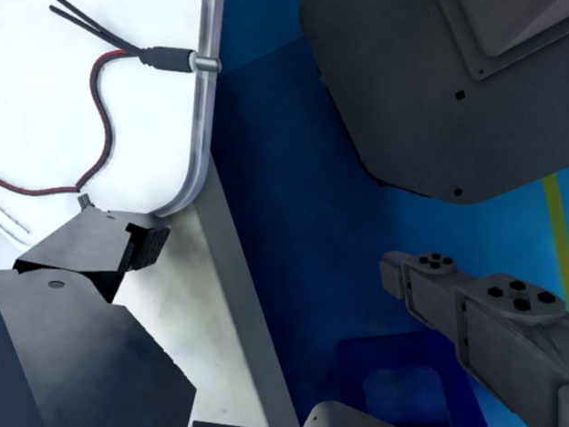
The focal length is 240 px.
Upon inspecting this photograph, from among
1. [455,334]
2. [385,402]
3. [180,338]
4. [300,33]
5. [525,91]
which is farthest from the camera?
[385,402]

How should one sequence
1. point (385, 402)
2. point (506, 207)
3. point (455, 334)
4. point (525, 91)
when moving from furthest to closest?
point (385, 402), point (506, 207), point (525, 91), point (455, 334)

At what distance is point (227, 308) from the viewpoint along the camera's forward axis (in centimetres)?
14.3

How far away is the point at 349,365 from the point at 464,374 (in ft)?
1.034

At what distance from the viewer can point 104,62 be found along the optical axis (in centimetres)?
12.7

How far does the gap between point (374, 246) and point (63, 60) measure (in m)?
0.811

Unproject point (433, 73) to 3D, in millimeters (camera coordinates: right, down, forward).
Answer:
(228, -211, 359)

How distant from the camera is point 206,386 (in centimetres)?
15.5

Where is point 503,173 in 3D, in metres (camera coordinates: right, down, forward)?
(0.334, -0.060, 0.346)

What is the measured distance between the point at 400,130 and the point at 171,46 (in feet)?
1.185

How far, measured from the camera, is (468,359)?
92 millimetres

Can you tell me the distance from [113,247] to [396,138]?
406mm

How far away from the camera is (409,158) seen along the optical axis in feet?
1.256

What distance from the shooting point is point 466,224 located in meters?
0.710

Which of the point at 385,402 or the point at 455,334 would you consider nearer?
the point at 455,334

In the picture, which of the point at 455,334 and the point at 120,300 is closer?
the point at 455,334

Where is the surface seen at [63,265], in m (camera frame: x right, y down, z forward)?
(-0.056, 0.014, 0.067)

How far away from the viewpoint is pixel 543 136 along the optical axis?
326 mm

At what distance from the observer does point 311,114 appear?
81.3cm

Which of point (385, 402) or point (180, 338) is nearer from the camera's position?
point (180, 338)

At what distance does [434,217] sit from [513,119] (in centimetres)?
45.1

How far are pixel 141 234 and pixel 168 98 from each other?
0.064 m

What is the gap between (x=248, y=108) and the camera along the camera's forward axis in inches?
34.50
